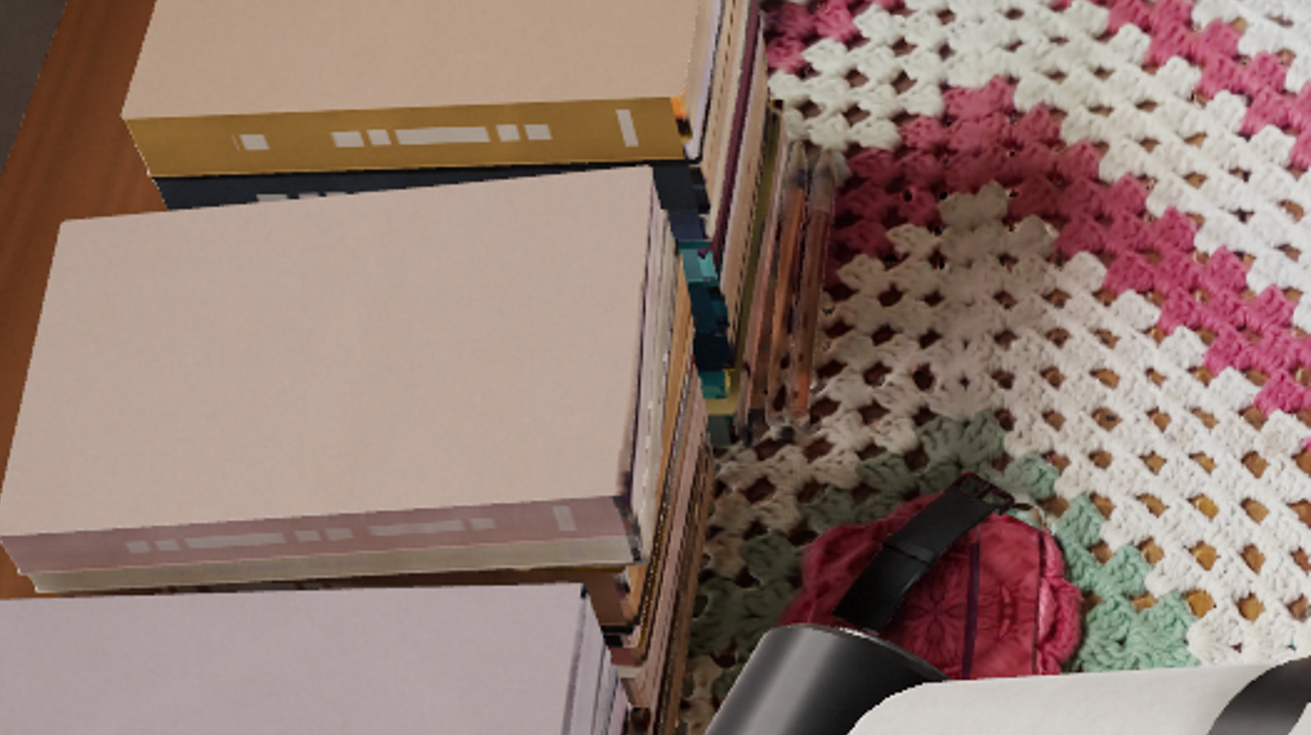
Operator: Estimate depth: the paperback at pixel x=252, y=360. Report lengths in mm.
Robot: ~930 millimetres
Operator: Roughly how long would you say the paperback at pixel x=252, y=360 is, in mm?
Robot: ~218 millimetres
